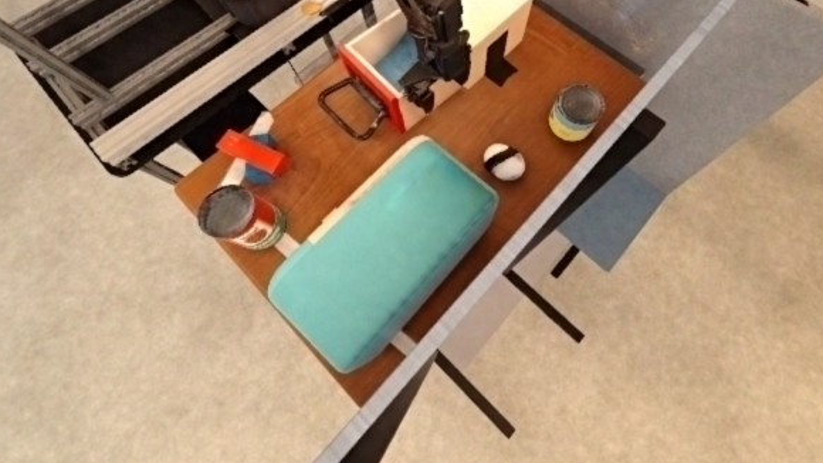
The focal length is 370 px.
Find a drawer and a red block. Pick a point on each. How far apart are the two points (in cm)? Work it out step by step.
Drawer: pixel (358, 48), depth ≈ 50.0 cm
Red block: pixel (268, 161), depth ≈ 46.9 cm
Gap across the image ≈ 18.7 cm
Depth gap = 50.0 - 46.9 = 3.1 cm
Total distance = √(gap across the image² + depth gap²) = √(18.7² + 3.1²) = 19.0 cm
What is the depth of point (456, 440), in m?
0.956
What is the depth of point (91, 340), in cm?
102.5
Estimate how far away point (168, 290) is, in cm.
107.5
